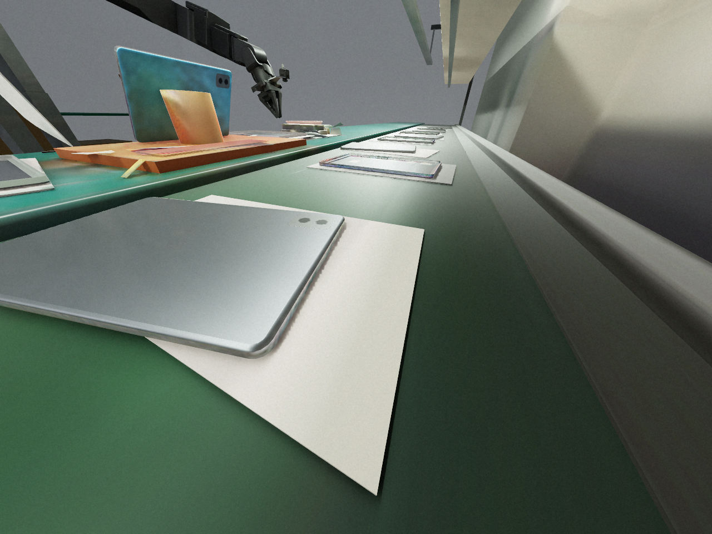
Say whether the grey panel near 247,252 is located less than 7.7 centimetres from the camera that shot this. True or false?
False
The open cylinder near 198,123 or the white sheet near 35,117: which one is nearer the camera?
The white sheet
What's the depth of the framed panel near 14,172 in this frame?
29.0 centimetres
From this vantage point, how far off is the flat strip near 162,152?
36.3 centimetres
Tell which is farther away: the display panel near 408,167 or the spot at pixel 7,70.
The spot at pixel 7,70
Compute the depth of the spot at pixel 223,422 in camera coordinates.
8.3 centimetres
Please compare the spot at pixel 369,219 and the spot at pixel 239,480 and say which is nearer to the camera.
The spot at pixel 239,480
